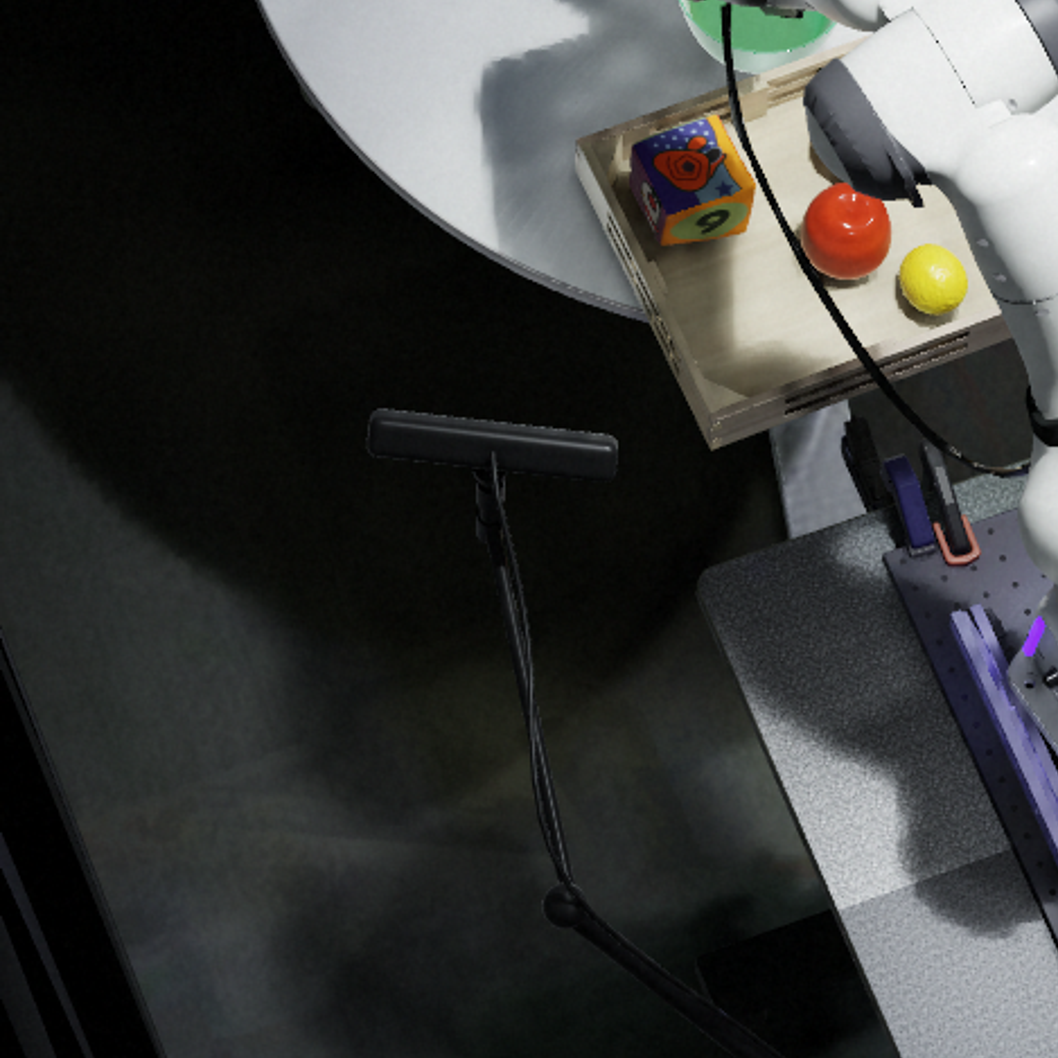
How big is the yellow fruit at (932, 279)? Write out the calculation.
Real size ≈ 5.8 cm
Edge pixels: (917, 248), (948, 310)
Size in pixels = √((948 - 917)² + (310 - 248)²) = 69 px
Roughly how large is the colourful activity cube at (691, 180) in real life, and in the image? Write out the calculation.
Real size ≈ 10.2 cm
Edge pixels: (666, 130), (719, 237)
Size in pixels = √((719 - 666)² + (237 - 130)²) = 119 px
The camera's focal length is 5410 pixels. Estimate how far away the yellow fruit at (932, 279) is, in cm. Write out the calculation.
Depth = focal length × real size / size in pixels = 5410 × 5.8 / 69 = 454.8 cm
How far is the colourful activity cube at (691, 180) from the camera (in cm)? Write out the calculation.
Depth = focal length × real size / size in pixels = 5410 × 10.2 / 119 = 463.7 cm
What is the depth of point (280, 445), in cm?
521.0
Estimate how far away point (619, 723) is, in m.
5.097
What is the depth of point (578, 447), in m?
3.778
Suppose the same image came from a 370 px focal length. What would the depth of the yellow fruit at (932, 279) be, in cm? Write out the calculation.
Depth = focal length × real size / size in pixels = 370 × 5.8 / 69 = 31.1 cm
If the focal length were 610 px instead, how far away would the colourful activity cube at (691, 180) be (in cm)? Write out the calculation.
Depth = focal length × real size / size in pixels = 610 × 10.2 / 119 = 52.3 cm
